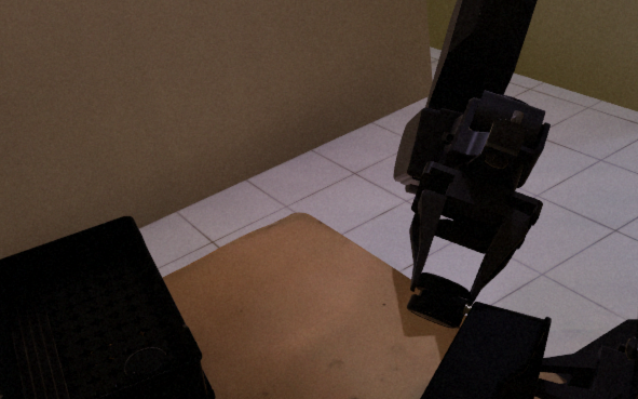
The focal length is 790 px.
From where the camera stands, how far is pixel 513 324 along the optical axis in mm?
604

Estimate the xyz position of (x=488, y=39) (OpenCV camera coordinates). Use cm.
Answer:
(19.9, -18.6, 96.7)

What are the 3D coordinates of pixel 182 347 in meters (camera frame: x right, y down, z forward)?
(-0.146, 0.159, 0.837)

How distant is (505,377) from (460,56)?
1.709 feet

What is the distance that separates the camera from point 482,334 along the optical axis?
0.601m

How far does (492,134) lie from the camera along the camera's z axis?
0.610m

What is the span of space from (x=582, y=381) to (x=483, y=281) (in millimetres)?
122

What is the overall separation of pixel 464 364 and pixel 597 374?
0.431 feet

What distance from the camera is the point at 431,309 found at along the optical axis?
0.628 meters

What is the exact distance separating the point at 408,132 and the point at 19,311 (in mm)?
522

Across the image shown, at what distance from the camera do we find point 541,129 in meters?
0.721

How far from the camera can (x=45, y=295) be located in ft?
3.172

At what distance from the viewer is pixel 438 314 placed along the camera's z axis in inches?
24.69

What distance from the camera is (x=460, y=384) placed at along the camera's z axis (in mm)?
570

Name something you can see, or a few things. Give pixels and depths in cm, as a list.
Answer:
- rod (24,318): 91.3 cm
